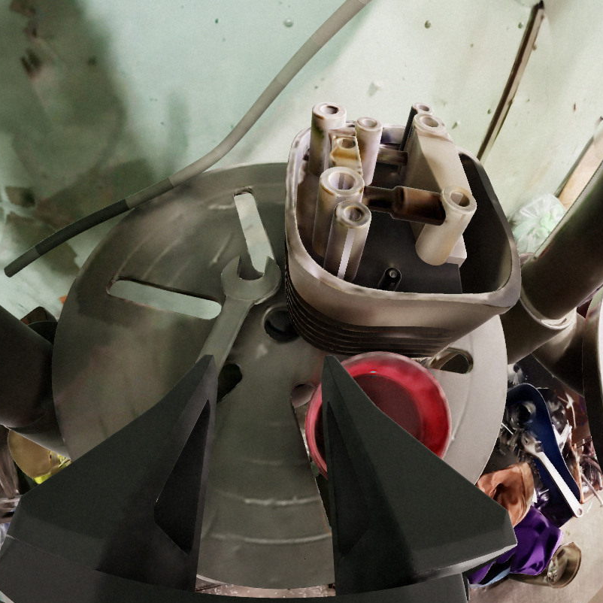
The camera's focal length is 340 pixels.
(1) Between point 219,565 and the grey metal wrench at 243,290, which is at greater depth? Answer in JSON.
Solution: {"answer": "grey metal wrench at 243,290"}
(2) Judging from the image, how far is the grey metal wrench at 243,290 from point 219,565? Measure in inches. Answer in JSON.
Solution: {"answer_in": 5.7}
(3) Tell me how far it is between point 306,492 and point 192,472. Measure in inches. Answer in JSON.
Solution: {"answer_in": 3.0}
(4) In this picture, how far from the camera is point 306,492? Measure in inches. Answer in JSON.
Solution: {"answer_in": 5.6}
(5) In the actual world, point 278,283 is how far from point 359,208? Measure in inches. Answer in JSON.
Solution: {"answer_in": 3.4}
